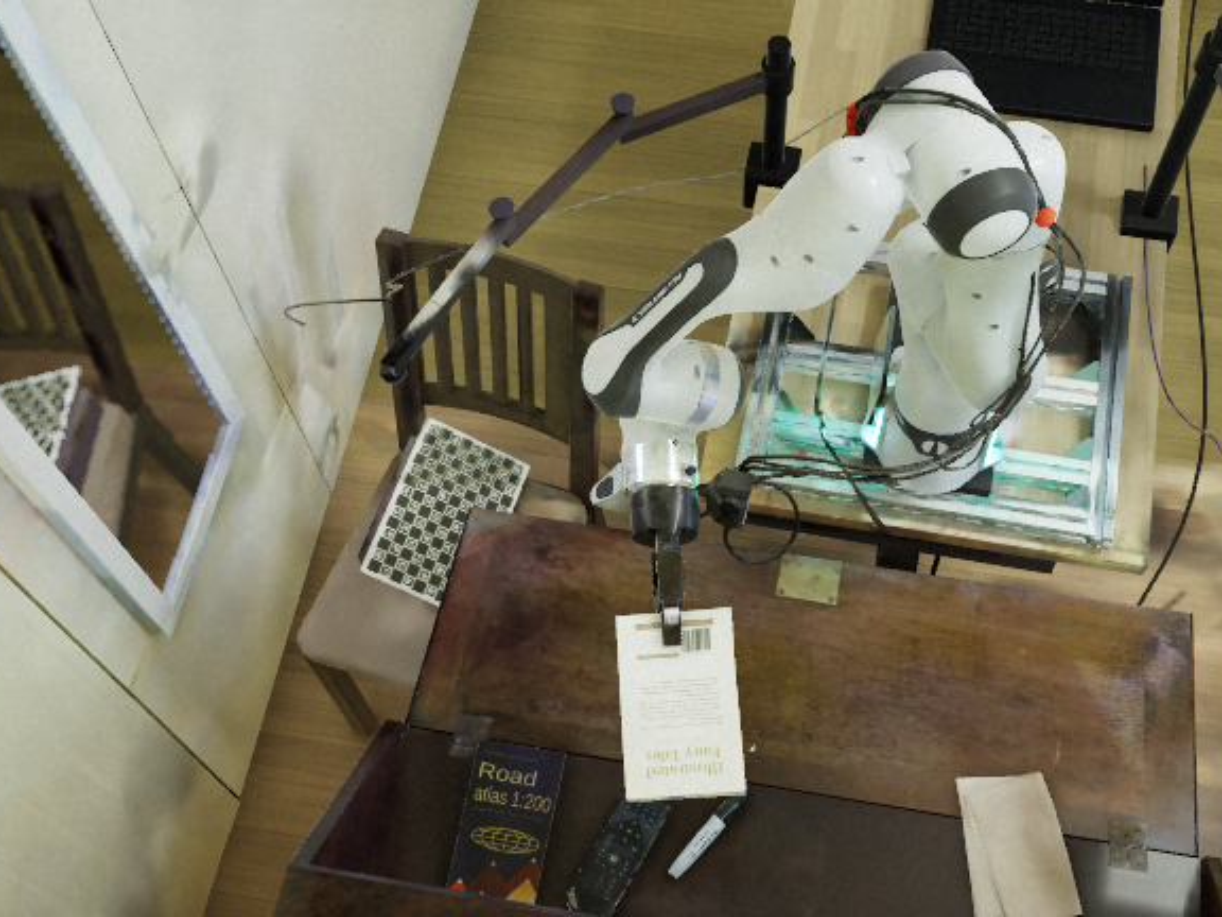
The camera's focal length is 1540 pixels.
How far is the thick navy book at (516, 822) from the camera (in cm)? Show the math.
Real span ≈ 10.6 cm
Edges: (462, 811), (549, 830)
Apparent span = √((549 − 462)² + (830 − 811)²) = 89 px
Depth = focal length × real span ÷ apparent span = 1540 × 10.6 ÷ 89 = 183.4 cm
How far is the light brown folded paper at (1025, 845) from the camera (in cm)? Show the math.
Real span ≈ 11.2 cm
Edges: (967, 854), (1062, 841)
Apparent span = √((1062 − 967)² + (854 − 841)²) = 96 px
Depth = focal length × real span ÷ apparent span = 1540 × 11.2 ÷ 96 = 179.7 cm
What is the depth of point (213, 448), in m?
2.315
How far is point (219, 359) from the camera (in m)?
2.330
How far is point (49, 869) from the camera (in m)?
2.024
